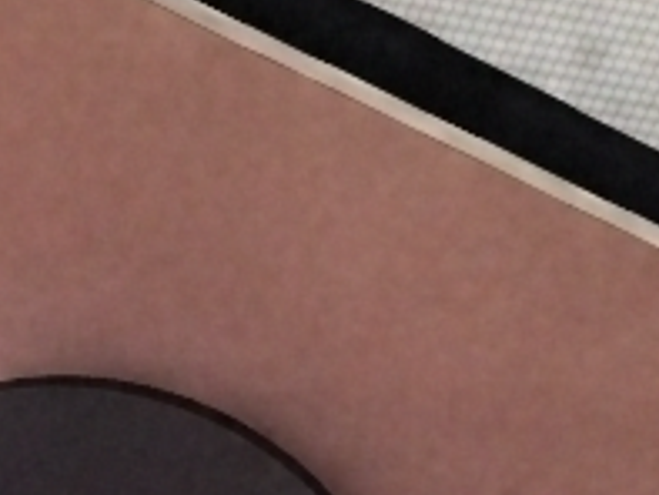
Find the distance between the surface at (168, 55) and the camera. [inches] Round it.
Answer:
Depth: 9 in.
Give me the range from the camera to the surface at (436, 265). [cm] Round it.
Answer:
The depth is 23 cm.
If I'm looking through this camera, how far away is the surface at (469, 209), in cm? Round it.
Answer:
It's roughly 23 cm from the lens.
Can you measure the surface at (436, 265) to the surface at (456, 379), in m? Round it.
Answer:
Roughly 0.02 m in a straight line.
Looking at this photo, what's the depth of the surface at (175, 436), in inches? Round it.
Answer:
Close to 10 in.
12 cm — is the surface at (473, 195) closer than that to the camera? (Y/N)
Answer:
N
